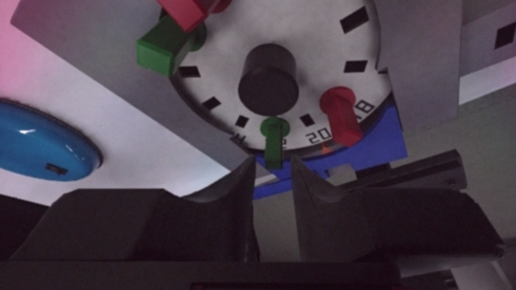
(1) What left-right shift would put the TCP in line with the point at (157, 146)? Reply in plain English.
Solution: Roughly 14.9 centimeters left.
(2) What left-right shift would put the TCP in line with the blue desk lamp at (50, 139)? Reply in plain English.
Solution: Roughly 23.8 centimeters left.
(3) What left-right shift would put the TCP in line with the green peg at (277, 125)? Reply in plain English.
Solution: Roughly 0.4 centimeters right.
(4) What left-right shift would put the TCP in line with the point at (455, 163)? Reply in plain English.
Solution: Roughly 23.3 centimeters right.
